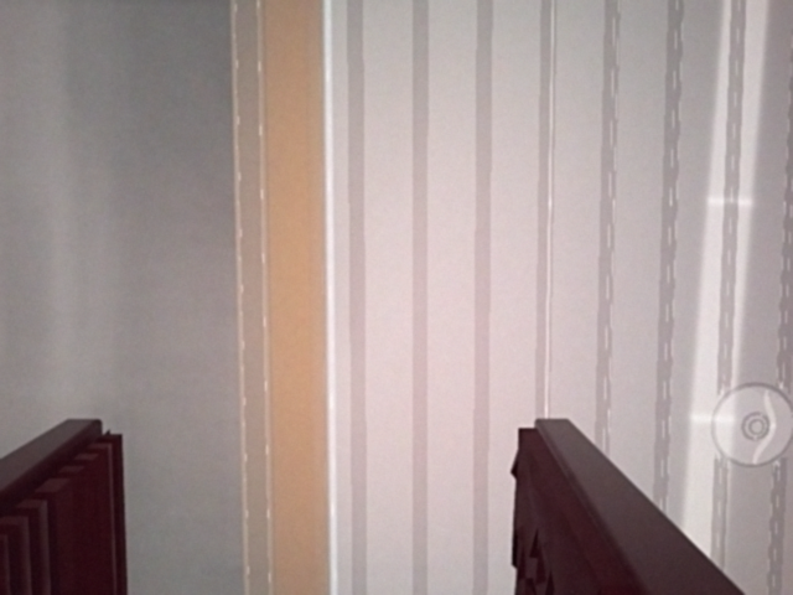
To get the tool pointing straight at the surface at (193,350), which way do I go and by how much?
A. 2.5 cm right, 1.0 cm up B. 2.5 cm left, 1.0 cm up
B.
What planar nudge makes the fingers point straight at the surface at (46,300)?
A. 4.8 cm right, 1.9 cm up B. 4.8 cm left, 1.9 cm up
B.
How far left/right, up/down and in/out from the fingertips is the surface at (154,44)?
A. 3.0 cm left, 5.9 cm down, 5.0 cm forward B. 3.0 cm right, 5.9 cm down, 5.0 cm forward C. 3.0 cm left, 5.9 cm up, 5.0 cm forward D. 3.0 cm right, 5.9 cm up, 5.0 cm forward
C.
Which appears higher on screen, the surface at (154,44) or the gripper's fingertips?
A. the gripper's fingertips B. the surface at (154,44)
B.
